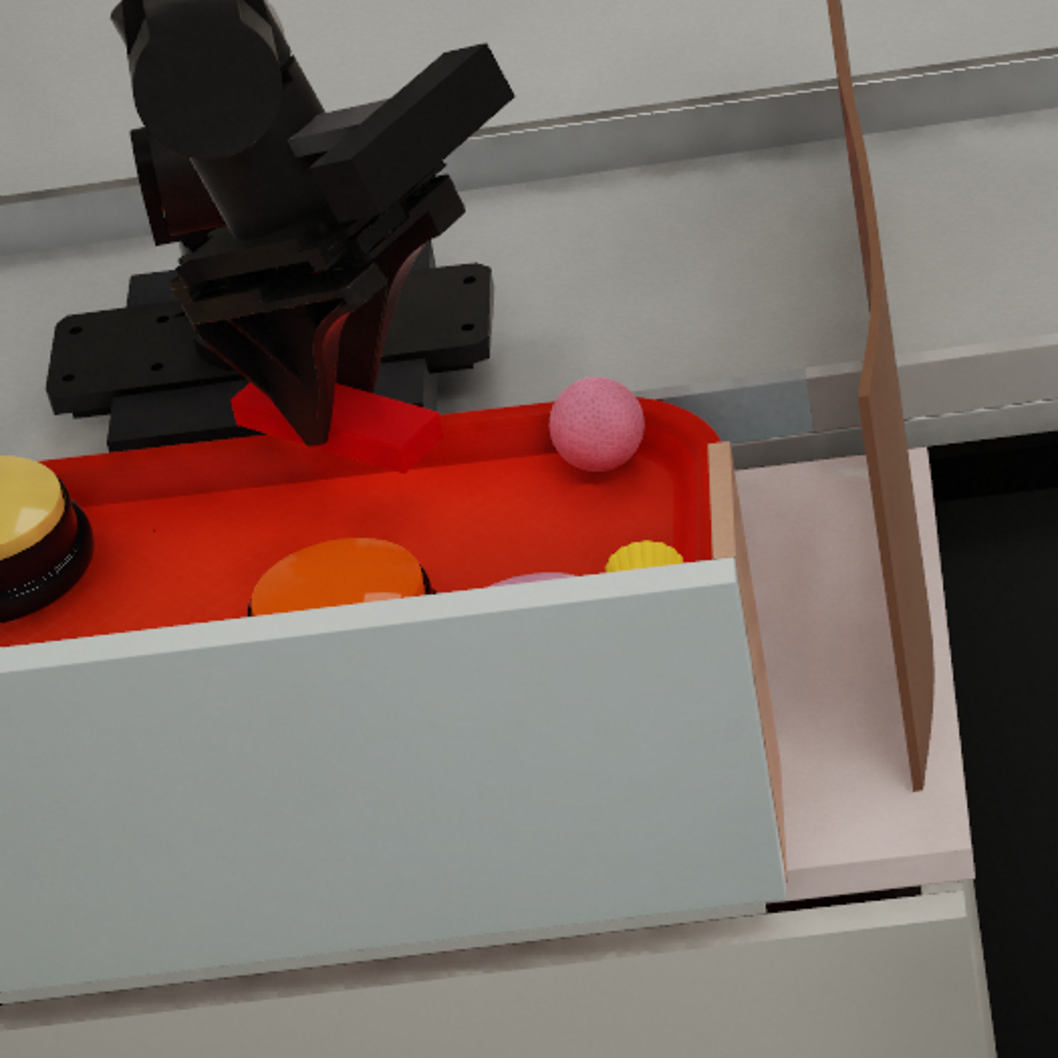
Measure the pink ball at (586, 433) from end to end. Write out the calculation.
Actual size ≈ 4.0 cm
Endpoints: (563, 457), (629, 391)
Size in the image = √((629 - 563)² + (457 - 391)²) = 93 px
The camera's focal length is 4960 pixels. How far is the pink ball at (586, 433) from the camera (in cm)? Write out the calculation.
Depth = focal length × actual size / size in the image = 4960 × 4.0 / 93 = 213.3 cm
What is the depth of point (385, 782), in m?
1.846
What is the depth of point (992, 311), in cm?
221.5
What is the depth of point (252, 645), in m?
1.811
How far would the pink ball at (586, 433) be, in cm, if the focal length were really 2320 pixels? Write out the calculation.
Depth = focal length × actual size / size in the image = 2320 × 4.0 / 93 = 99.8 cm
